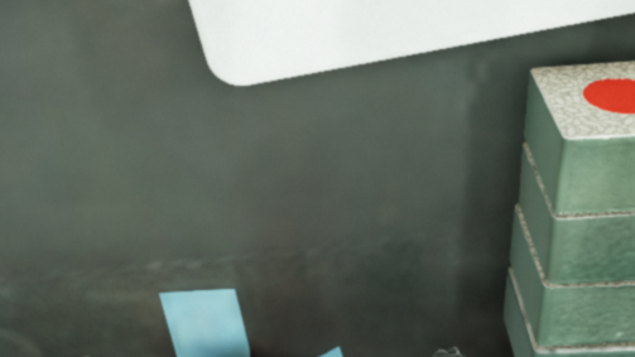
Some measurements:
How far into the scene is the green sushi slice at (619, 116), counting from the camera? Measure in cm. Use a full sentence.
From where the picture was taken, the green sushi slice at (619, 116) is about 18.2 centimetres away.
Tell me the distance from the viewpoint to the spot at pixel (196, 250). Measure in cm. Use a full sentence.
The camera sees the spot at pixel (196, 250) at a depth of 23.9 centimetres.
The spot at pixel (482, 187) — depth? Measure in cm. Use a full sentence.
The spot at pixel (482, 187) appears at a camera distance of 22.7 centimetres.
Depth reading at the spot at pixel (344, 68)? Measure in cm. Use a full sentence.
The scene depth at the spot at pixel (344, 68) is 20.6 centimetres.
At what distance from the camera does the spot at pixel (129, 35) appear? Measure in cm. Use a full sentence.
The image puts the spot at pixel (129, 35) at a depth of 20.0 centimetres.
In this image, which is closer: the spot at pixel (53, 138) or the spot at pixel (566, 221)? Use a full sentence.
Between the spot at pixel (566, 221) and the spot at pixel (53, 138), the nearer to the camera turns out to be the spot at pixel (566, 221).
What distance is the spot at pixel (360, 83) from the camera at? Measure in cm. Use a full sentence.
From the viewpoint of this photo, the spot at pixel (360, 83) is 20.8 centimetres away.
